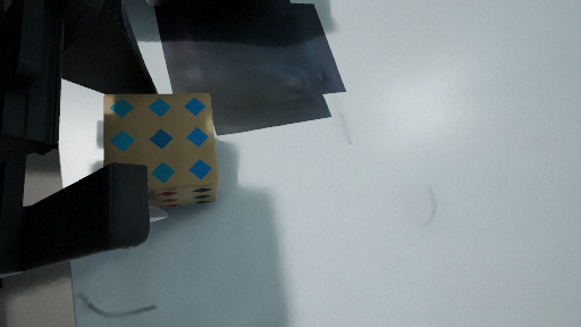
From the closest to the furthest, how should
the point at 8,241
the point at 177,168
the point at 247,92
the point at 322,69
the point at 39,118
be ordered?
1. the point at 39,118
2. the point at 8,241
3. the point at 177,168
4. the point at 247,92
5. the point at 322,69

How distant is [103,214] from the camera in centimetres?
6.9

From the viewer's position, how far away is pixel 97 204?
0.07 m

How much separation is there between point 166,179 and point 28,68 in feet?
0.33

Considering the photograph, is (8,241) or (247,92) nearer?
(8,241)

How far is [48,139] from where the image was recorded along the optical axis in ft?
0.22

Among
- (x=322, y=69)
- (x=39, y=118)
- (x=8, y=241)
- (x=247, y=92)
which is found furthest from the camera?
(x=322, y=69)

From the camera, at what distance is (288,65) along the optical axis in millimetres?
274

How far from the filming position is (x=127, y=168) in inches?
2.95

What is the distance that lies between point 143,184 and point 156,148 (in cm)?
9.3

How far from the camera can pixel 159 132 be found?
16.5 centimetres

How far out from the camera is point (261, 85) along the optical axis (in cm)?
25.9

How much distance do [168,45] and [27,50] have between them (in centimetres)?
20.3

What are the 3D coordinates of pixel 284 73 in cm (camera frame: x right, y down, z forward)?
(-0.6, -8.3, 27.0)

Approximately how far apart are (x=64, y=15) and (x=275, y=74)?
0.20m

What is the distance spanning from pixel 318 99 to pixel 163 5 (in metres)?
0.16

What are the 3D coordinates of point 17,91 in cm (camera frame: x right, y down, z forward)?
(-6.0, -1.6, 6.5)

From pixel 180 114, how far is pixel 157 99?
0.02m

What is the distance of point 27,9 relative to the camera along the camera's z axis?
0.07 metres

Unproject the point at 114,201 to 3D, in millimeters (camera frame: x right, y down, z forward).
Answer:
(-42, 9, 70)

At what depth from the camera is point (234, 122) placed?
9.53 inches

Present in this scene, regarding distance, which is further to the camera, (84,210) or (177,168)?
(177,168)

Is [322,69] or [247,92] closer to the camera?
[247,92]
